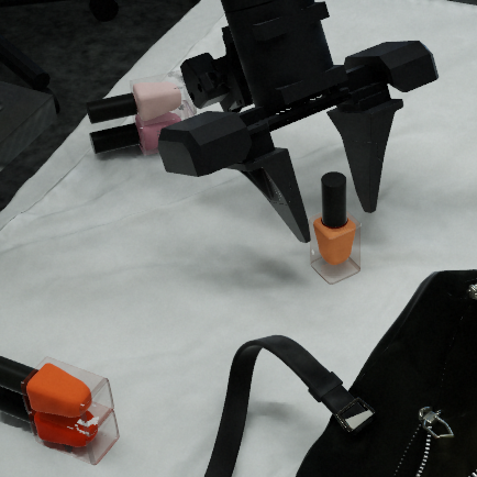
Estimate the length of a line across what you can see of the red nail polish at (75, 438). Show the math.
Real size ~ 5.1 cm
Opposite edges: (34, 440), (119, 437)
Size in the image = sqrt((119 - 34)**2 + (440 - 437)**2) = 85 px
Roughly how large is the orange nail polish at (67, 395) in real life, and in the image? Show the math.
Real size ~ 5.3 cm
Opposite edges: (23, 379), (110, 412)
Size in the image = sqrt((110 - 23)**2 + (412 - 379)**2) = 93 px
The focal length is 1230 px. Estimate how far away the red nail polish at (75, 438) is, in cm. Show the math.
Depth = focal length * real size / size in the image = 1230 * 5.1 / 85 = 73.8 cm
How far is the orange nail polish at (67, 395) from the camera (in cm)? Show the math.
Depth = focal length * real size / size in the image = 1230 * 5.3 / 93 = 70.1 cm
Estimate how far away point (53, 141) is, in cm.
231.8
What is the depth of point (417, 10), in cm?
112.4
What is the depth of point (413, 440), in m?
0.68
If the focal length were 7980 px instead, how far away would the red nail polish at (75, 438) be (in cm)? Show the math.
Depth = focal length * real size / size in the image = 7980 * 5.1 / 85 = 478.8 cm
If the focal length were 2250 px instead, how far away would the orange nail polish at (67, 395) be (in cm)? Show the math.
Depth = focal length * real size / size in the image = 2250 * 5.3 / 93 = 128.2 cm
